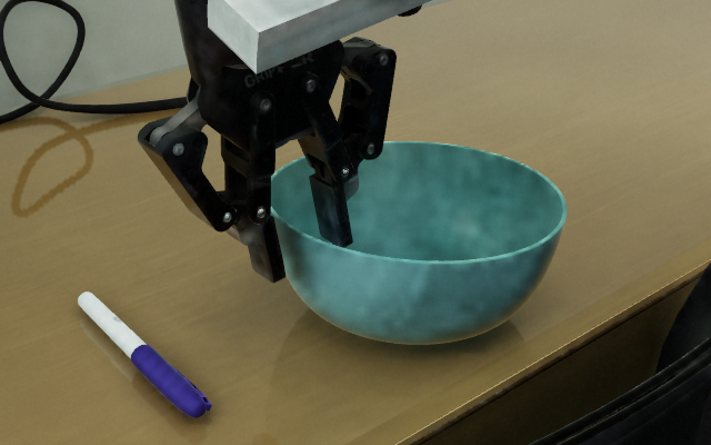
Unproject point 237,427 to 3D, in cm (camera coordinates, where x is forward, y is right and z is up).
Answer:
(61.9, -5.8, -10.1)

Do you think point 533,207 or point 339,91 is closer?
point 533,207

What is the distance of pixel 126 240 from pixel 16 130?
0.228 meters

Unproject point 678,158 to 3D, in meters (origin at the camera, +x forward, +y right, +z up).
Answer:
(0.967, 0.249, 0.049)

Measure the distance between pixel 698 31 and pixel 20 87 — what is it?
0.702 m

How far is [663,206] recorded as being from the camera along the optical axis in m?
0.882

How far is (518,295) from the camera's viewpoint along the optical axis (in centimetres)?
66.6

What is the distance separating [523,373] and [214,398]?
167 millimetres

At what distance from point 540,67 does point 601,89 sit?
77 millimetres

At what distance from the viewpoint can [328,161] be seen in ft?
2.086

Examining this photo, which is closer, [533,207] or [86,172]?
[533,207]

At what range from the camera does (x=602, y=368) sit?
0.740 m

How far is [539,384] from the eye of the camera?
0.690m

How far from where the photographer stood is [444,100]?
107.7cm

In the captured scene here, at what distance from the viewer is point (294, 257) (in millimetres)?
666

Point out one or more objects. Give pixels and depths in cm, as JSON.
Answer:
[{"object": "black power cord", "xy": [39, 100], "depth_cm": 98.4}]

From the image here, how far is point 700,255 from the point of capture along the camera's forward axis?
811 mm

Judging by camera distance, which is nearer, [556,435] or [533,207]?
[556,435]
